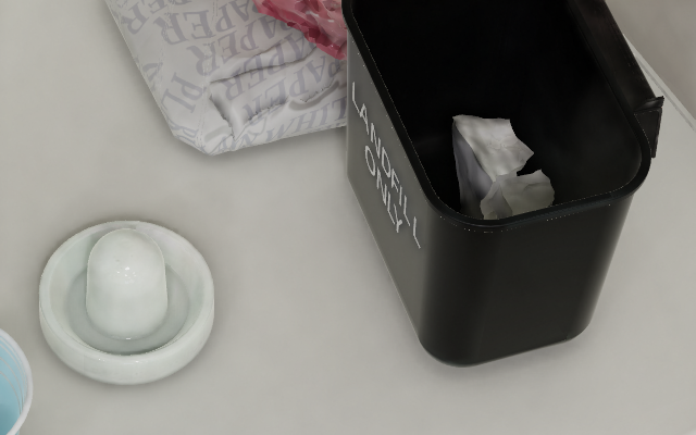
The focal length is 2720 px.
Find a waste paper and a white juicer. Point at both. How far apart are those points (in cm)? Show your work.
Waste paper: at (496, 139), depth ≈ 154.0 cm
White juicer: at (113, 272), depth ≈ 150.3 cm
Offset in the image plane ≈ 22.7 cm
Depth offset = 154.0 − 150.3 = 3.7 cm
Total distance = √(offset in the image plane² + depth offset²) = √(22.7² + 3.7²) = 23.0 cm
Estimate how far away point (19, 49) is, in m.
1.671
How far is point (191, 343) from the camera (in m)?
1.529
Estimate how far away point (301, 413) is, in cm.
152.8
